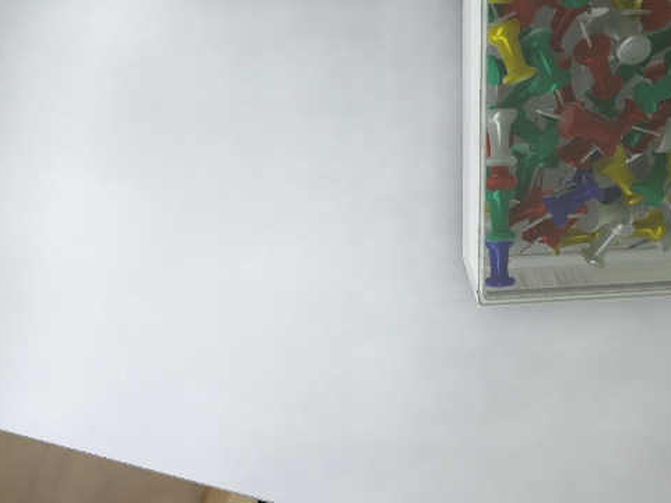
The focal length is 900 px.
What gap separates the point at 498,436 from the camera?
259 millimetres

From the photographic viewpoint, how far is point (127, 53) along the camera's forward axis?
8.32 inches

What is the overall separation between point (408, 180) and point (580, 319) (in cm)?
6.2

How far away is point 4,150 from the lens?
0.725 feet

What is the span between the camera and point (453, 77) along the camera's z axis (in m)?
0.215

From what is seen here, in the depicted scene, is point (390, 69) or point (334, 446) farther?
point (334, 446)

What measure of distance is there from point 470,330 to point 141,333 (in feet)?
0.291

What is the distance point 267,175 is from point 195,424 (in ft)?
0.258

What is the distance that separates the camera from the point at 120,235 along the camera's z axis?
0.758 feet

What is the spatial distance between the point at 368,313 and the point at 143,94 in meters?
0.081

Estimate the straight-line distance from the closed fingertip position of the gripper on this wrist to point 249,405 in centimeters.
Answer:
15.5

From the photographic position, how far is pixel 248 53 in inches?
8.33

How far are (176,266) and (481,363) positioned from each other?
0.087 metres

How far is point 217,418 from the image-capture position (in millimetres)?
255

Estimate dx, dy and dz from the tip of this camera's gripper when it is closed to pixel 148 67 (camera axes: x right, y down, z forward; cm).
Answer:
(-4.1, -6.1, 11.1)

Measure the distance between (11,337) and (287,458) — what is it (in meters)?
0.084

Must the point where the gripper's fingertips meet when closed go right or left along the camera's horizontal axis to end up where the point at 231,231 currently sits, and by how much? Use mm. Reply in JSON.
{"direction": "left", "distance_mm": 23}

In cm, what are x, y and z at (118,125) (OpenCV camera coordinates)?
(-5.3, -3.1, 21.9)

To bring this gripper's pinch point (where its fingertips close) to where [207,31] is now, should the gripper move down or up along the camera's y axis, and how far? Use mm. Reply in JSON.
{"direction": "up", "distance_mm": 69}

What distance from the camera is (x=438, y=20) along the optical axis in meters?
0.209

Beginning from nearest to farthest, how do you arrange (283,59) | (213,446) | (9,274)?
(283,59), (9,274), (213,446)

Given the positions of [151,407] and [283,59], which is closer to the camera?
[283,59]

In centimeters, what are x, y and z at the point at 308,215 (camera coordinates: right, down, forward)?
(-0.7, -0.9, 22.9)

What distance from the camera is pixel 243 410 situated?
25.4cm

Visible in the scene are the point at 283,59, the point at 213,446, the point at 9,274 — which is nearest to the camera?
the point at 283,59

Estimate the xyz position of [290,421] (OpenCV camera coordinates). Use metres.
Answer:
(-0.013, 0.048, 0.256)

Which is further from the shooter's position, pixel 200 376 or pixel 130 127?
pixel 200 376
